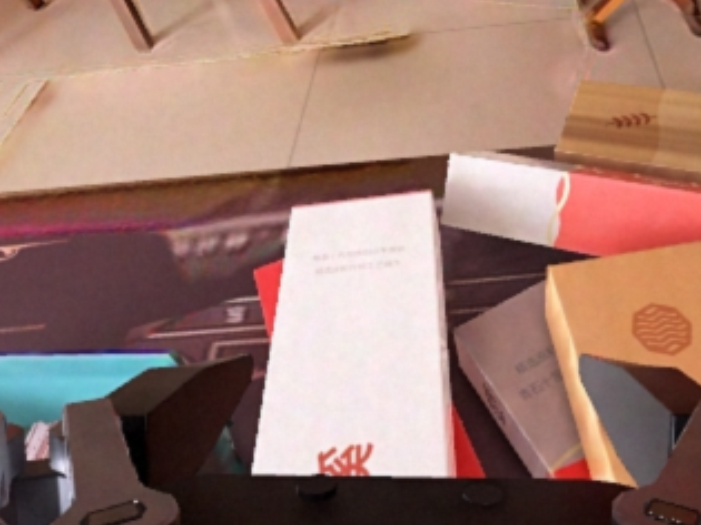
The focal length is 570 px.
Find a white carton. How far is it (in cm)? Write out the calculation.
Pixel: (359, 390)
Endpoints: (274, 331), (447, 333)
Span in pixels = √((447 - 274)² + (333 - 331)²) = 173 px
Physical span ≈ 9.2 cm
Distance = focal length · physical span / span in pixels = 570 · 9.2 / 173 = 30.3 cm
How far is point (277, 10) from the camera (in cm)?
147.3
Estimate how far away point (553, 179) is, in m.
0.352
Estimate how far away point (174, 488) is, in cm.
6.9
